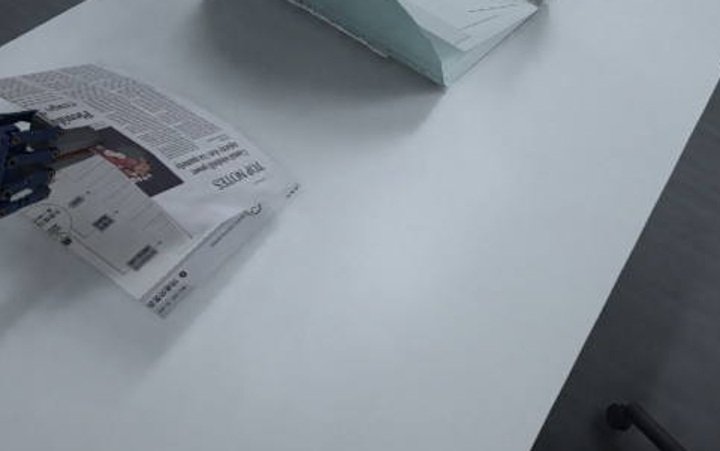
Input: I want to know how far the newspaper sheet at (184, 173) is from the camera. Give it in centimeters.
Output: 63.1 centimetres.
Input: From this vantage point, how far off is the surface at (175, 159), in centimeters?
Output: 63.9 centimetres.
Input: Please report the distance between the lens and the surface at (364, 432). Give it in centimeters.
Output: 60.8 centimetres.
